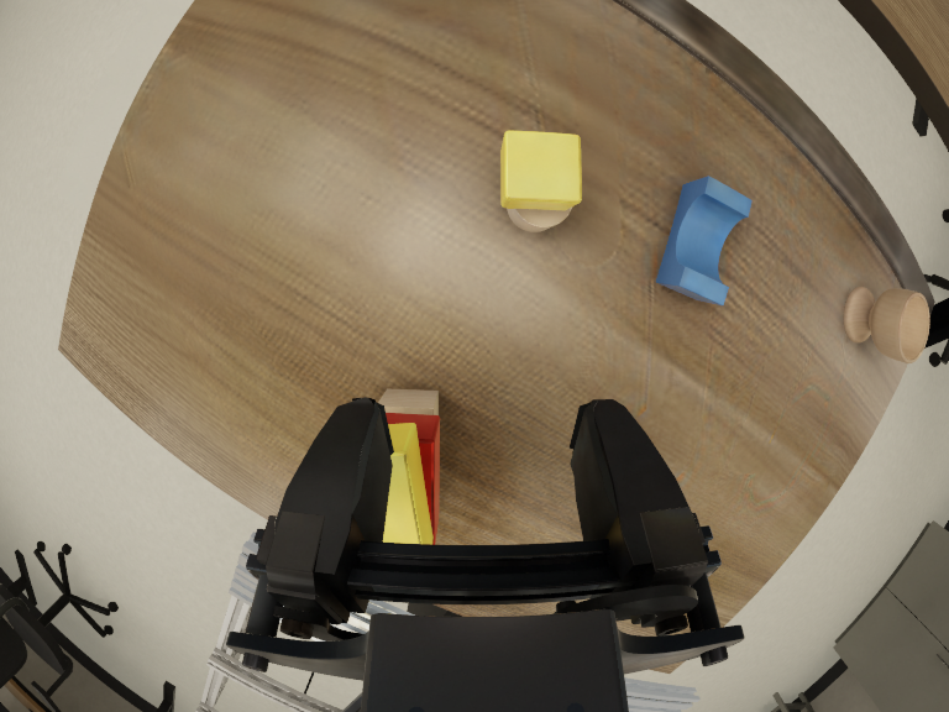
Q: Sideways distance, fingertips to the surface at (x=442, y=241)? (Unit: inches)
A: Left: 0.7 in.
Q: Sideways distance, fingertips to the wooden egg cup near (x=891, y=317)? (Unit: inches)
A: Right: 10.3 in.
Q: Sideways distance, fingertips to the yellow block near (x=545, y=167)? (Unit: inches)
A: Right: 1.0 in.
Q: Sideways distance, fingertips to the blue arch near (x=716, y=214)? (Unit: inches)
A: Right: 5.0 in.
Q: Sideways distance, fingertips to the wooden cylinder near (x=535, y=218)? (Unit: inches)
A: Right: 1.0 in.
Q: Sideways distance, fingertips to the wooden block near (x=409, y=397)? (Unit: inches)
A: Left: 1.4 in.
